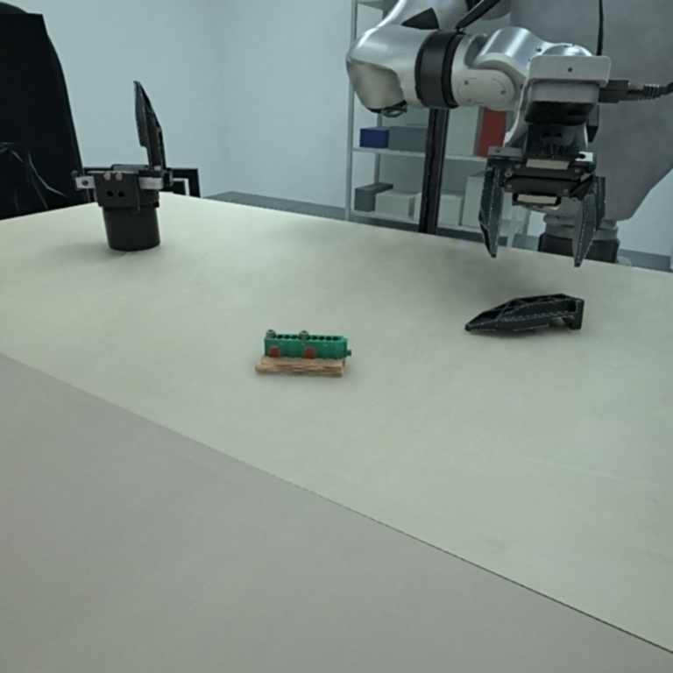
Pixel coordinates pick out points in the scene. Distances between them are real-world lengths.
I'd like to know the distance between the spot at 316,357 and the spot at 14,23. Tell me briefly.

Estimated: 141.6 centimeters.

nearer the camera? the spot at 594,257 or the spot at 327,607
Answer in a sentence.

The spot at 327,607 is the nearer one.

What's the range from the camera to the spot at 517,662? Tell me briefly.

14.8 centimeters or so.

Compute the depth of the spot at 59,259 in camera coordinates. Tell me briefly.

46.8 centimeters or so.

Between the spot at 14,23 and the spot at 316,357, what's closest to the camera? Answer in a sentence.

The spot at 316,357 is nearer.

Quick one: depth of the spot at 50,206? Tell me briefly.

124.7 centimeters, roughly.

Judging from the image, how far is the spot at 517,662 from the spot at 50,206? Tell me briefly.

roughly 139.0 centimeters

